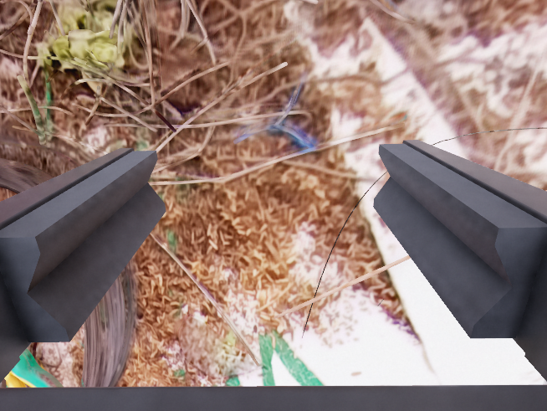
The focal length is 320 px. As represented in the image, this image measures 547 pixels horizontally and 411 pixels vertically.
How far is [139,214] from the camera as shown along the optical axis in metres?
0.09

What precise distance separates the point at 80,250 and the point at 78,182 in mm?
16

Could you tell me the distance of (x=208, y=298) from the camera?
0.26 m

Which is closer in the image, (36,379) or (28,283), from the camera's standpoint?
(28,283)

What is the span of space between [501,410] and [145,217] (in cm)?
8.8

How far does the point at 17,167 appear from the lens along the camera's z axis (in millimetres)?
292

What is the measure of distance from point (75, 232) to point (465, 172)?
7.9 cm

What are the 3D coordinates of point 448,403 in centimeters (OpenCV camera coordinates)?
(1.2, 1.3, 2.3)

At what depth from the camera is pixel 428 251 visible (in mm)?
72

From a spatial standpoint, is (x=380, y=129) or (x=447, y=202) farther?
(x=380, y=129)

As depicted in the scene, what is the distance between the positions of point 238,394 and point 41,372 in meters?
0.36

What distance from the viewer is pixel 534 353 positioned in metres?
0.05

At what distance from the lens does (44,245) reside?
50 millimetres

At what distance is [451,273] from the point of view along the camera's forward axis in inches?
2.51

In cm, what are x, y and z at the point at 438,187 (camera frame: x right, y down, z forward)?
(3.3, -0.4, 6.4)

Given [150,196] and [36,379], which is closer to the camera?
[150,196]

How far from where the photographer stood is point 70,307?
0.06m
